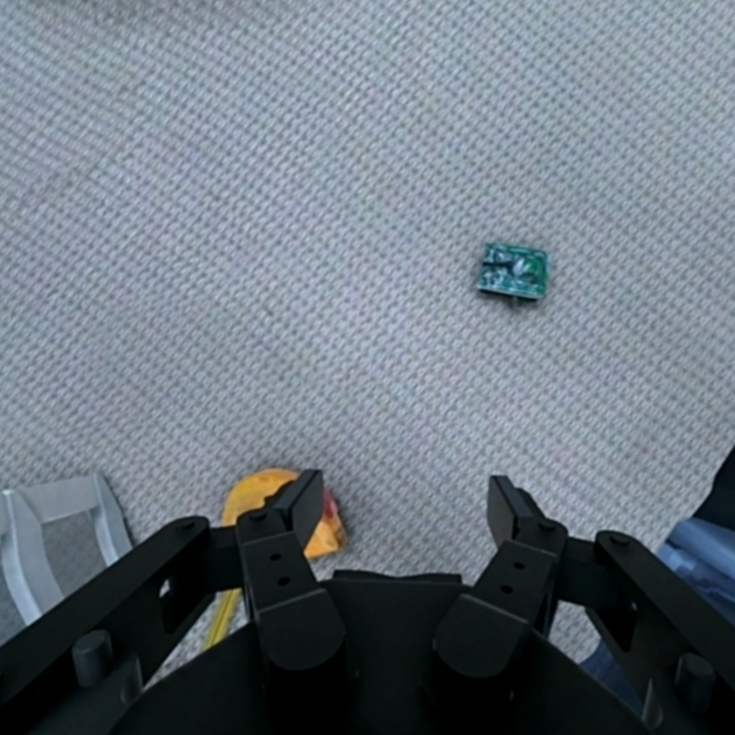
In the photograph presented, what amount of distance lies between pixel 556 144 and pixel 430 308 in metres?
0.164

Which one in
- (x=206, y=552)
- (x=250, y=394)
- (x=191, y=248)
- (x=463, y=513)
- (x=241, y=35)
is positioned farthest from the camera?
(x=241, y=35)

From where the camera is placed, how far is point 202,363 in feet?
1.006

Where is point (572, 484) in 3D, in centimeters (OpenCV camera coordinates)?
(15.9, 9.2, 24.9)

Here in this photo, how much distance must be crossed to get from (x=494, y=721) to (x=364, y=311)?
0.873 ft

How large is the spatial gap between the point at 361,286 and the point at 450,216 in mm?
90

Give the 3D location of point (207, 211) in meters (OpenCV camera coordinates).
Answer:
(-0.123, -0.120, 0.326)

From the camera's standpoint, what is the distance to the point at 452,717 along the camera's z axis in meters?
0.046

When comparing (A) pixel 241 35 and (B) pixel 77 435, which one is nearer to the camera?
(B) pixel 77 435

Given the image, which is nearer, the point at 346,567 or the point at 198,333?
the point at 346,567

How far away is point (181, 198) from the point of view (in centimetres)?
33.1

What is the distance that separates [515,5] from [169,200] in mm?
321

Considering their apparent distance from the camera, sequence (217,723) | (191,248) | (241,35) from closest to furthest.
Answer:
(217,723) < (191,248) < (241,35)

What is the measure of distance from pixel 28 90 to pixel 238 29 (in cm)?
18.2

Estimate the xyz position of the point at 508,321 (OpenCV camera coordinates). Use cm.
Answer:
(11.4, -3.2, 27.6)

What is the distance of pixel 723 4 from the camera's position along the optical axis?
288mm

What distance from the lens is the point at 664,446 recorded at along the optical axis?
9.54 inches

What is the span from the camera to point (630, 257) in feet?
0.882

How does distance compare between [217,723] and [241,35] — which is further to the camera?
[241,35]

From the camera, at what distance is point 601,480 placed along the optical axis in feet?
0.806

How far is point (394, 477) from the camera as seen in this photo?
0.886 feet

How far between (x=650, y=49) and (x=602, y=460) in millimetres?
328

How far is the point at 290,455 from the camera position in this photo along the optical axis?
285 mm
